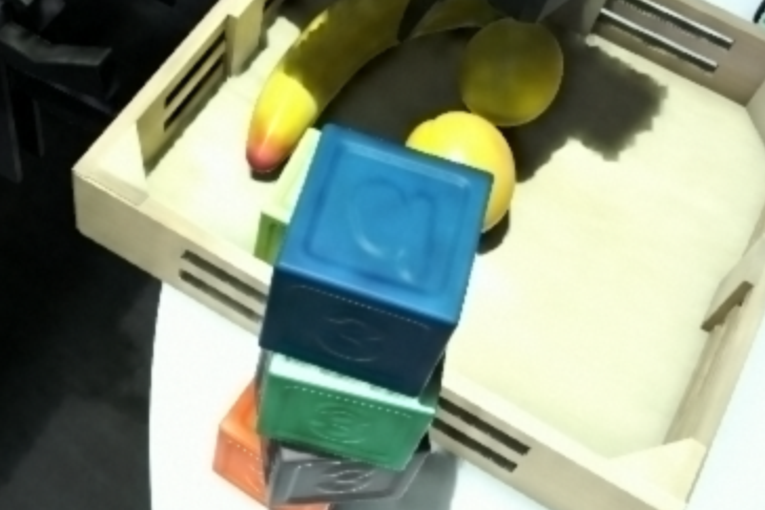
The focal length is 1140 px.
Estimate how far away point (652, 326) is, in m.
0.552
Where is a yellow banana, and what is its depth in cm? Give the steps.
Location: (377, 17)
Opposite edges: (300, 35), (346, 80)
Apparent span = √((346 − 300)² + (80 − 35)²) = 64 px
True span ≈ 3.4 cm
Distance from the camera = focal length × true span ÷ apparent span = 1140 × 3.4 ÷ 64 = 60.6 cm
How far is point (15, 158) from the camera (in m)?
0.774
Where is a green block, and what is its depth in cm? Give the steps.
Location: (322, 425)
Opposite edges: (267, 372), (436, 412)
Apparent span = √((436 − 267)² + (412 − 372)²) = 174 px
True span ≈ 5.3 cm
Distance from the camera = focal length × true span ÷ apparent span = 1140 × 5.3 ÷ 174 = 34.7 cm
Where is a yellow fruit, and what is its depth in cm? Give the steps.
Location: (511, 93)
Opposite edges: (458, 71), (562, 71)
Apparent span = 562 − 458 = 104 px
True span ≈ 5.3 cm
Distance from the camera = focal length × true span ÷ apparent span = 1140 × 5.3 ÷ 104 = 58.1 cm
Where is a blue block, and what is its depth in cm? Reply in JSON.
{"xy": [381, 309], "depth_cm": 31.2}
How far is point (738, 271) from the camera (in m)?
0.535
